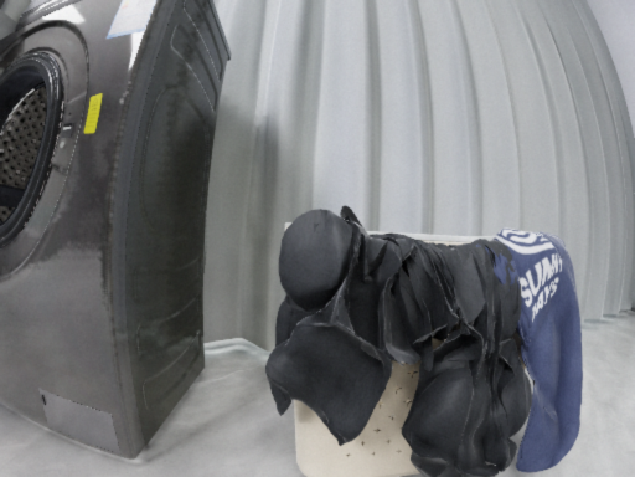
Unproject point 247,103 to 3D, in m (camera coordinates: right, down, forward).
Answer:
(-0.226, -0.433, 0.876)

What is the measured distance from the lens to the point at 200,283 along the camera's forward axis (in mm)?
636

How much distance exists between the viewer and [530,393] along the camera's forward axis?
0.806 feet

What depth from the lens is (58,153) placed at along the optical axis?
283 millimetres

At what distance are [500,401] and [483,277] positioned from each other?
15.4 cm

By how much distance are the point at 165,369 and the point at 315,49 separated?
1037 mm

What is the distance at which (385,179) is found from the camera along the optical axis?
914mm

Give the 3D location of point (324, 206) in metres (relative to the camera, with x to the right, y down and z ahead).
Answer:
(0.020, -0.095, 0.891)

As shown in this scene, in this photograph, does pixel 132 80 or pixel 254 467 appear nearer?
pixel 132 80

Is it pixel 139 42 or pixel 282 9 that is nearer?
pixel 139 42

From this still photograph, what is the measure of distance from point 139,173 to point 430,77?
3.362 feet

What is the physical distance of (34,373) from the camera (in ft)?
0.885

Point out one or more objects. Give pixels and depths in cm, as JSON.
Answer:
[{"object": "black clothing", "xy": [468, 291], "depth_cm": 28.3}, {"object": "navy blue shirt", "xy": [553, 340], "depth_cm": 28.2}]

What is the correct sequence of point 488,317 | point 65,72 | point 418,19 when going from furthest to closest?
point 418,19 → point 65,72 → point 488,317

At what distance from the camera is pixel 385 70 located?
921 millimetres

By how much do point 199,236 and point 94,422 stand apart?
0.433 m

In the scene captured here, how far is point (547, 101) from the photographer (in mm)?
931

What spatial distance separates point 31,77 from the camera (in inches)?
12.09
